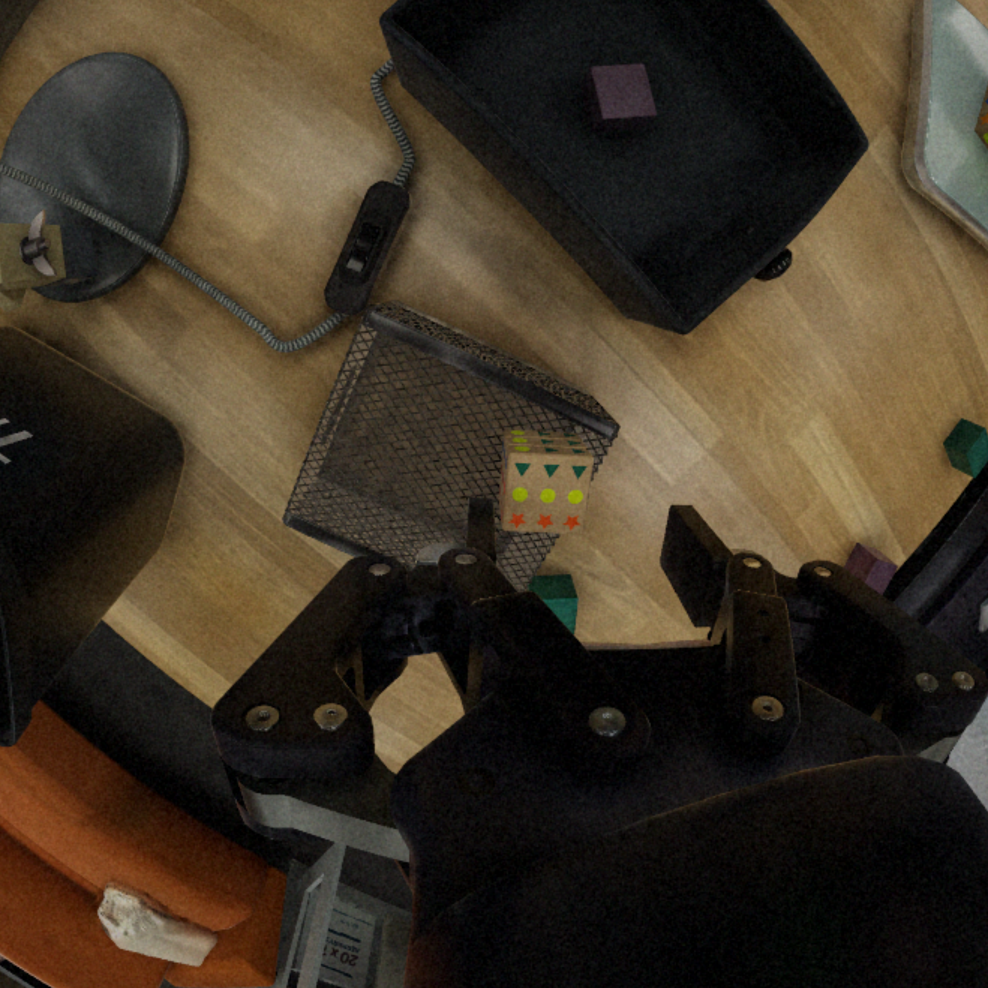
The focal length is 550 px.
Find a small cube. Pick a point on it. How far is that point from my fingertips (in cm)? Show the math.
Where the fingertips would meet: pixel (579, 525), depth ≈ 16.6 cm
Small cube: pixel (532, 499), depth ≈ 18.5 cm
Ahead = object depth - fingertip depth = 18.5 - 16.6 = 1.9 cm
Right of the fingertips ≈ -1.2 cm
Down from the fingertips ≈ -0.6 cm
Distance = √(ahead² + right² + down²) = √(1.9² + (-1.2)² + (-0.6)²) = 2.3 cm
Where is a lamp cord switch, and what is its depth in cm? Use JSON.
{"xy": [368, 228], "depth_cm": 22.5}
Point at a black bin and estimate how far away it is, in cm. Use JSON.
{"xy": [538, 26], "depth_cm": 20.3}
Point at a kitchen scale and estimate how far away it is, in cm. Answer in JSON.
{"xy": [937, 75], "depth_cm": 17.1}
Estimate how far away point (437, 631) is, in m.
0.117
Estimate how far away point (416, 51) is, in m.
0.160
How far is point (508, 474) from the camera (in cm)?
18.3
